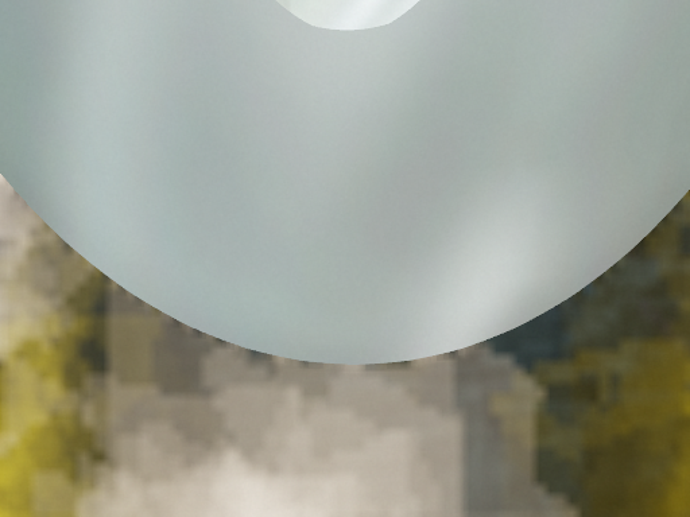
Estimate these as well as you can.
please estimate depth for the spot at [357, 214]
A rough figure will do.
Answer:
Approx. 0.02 metres.
What depth would a depth sensor at the camera report for the spot at [150, 35]? A rough figure will do.
Answer:
Approx. 0.02 metres.
What depth does the camera see the spot at [130, 230] at? A rough figure will do.
Answer:
Approx. 0.02 metres.
Now find how far the spot at [307, 55] is from the spot at [683, 284]. A rough figure will do.
Answer:
Approx. 0.01 metres.
In this picture, how far from the camera is the spot at [302, 173]? A rough figure will do.
Answer:
Approx. 0.02 metres.
